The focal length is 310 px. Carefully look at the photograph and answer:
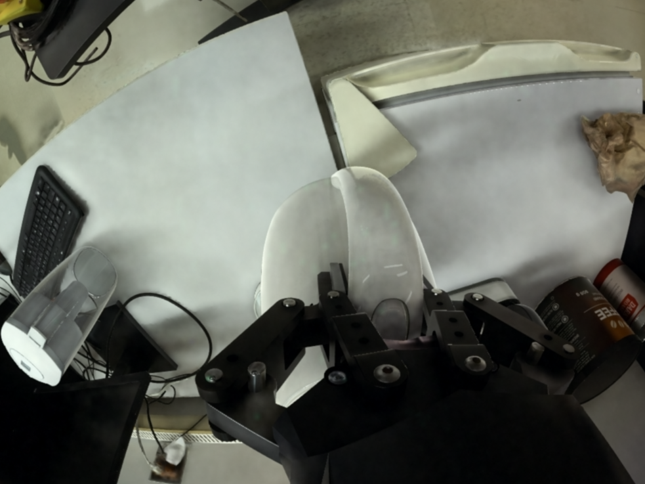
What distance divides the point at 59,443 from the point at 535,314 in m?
0.793

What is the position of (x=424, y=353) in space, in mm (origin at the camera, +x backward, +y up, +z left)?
(-93, -36, -33)

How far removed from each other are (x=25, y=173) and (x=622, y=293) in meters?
1.160

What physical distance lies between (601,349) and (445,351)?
16.85 inches

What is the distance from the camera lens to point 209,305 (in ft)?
1.943

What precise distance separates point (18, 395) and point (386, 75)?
1.156 meters

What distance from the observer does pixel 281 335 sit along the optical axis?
0.104 metres

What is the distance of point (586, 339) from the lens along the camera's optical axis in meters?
0.320

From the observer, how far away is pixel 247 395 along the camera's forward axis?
3.32 inches

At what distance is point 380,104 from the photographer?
0.971 feet

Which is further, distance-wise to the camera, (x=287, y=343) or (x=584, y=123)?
(x=584, y=123)

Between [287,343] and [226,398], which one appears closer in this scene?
[226,398]

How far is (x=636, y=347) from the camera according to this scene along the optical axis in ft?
0.920

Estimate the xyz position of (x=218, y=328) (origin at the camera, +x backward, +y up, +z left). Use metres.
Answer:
(-0.627, -0.187, 0.226)

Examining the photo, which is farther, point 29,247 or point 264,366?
point 29,247

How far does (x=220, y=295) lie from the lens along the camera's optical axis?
0.579 meters

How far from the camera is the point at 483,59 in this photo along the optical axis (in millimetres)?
258
